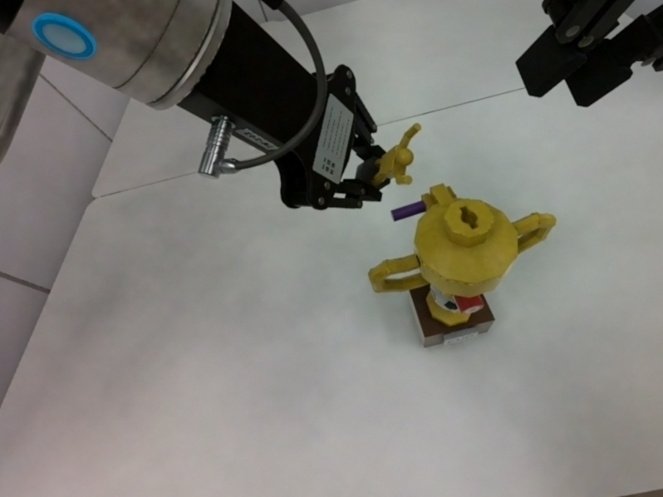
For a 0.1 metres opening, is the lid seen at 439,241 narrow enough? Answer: yes
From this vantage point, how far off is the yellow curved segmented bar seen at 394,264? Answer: about 0.236 metres
